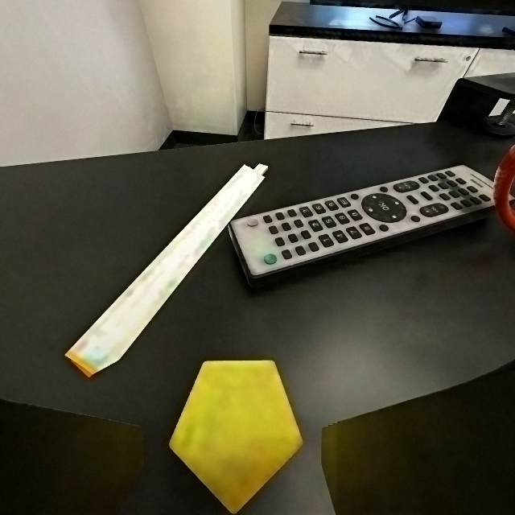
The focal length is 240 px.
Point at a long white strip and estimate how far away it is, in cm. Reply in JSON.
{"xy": [179, 255], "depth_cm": 16.0}
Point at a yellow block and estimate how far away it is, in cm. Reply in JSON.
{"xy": [246, 447], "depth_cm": 7.3}
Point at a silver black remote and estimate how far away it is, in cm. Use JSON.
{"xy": [275, 234], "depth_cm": 15.1}
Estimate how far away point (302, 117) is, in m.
1.375
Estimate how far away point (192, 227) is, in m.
0.174
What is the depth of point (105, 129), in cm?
113.3
